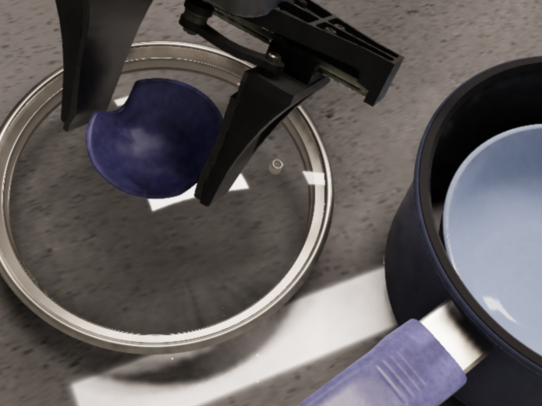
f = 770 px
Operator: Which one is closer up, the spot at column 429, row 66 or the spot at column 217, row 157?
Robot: The spot at column 217, row 157
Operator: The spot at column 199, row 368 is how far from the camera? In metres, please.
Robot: 0.361 meters
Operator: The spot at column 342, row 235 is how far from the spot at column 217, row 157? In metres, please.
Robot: 0.119 meters
